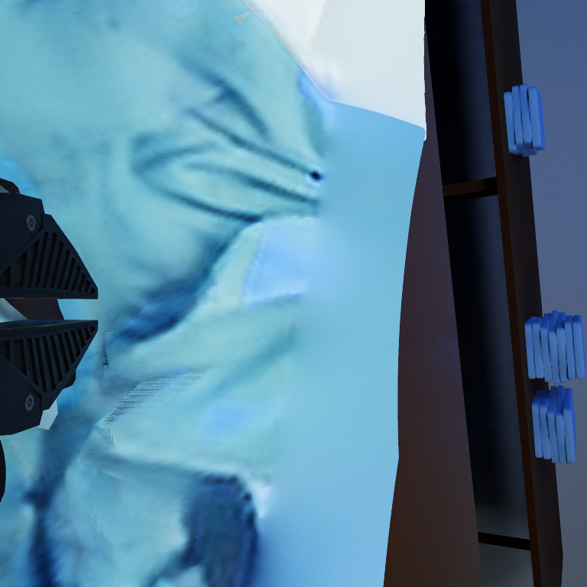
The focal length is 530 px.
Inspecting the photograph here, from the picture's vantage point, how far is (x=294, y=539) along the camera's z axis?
0.267 m

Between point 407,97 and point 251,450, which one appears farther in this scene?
point 407,97

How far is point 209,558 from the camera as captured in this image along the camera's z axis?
0.805ft

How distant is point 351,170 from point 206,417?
20.0 cm

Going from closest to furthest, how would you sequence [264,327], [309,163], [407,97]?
[264,327]
[309,163]
[407,97]

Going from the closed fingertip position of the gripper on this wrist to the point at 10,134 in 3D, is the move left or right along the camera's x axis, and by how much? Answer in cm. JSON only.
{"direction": "left", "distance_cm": 4.6}

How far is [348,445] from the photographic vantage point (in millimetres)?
318

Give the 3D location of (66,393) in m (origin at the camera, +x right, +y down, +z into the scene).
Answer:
(-0.119, 0.052, 0.279)

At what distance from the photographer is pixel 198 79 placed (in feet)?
0.945

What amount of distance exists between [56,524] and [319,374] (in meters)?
0.155

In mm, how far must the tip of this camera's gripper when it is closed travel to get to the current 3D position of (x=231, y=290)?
96

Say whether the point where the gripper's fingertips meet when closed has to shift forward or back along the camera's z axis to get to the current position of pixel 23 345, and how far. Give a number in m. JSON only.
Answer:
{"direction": "back", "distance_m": 0.050}

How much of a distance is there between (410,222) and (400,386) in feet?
1.031

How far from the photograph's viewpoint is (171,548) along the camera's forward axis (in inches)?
9.54

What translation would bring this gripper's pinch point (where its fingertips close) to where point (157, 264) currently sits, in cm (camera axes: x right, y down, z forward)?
(0.7, -2.3, 11.2)

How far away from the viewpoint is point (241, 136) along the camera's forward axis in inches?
11.84

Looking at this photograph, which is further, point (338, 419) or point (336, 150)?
point (336, 150)

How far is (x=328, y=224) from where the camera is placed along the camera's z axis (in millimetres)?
332

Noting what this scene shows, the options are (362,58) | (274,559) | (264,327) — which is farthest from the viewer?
(362,58)

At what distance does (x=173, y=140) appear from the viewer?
0.293 m

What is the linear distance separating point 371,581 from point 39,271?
0.778ft

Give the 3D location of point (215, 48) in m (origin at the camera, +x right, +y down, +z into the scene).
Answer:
(-0.043, -0.135, 0.294)

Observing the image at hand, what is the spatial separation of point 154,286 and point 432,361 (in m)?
0.856

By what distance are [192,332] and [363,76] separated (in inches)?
8.99

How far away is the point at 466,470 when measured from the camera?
127.2 cm

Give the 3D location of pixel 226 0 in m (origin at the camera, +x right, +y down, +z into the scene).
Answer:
(-0.036, -0.158, 0.287)

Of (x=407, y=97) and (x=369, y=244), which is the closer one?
(x=369, y=244)
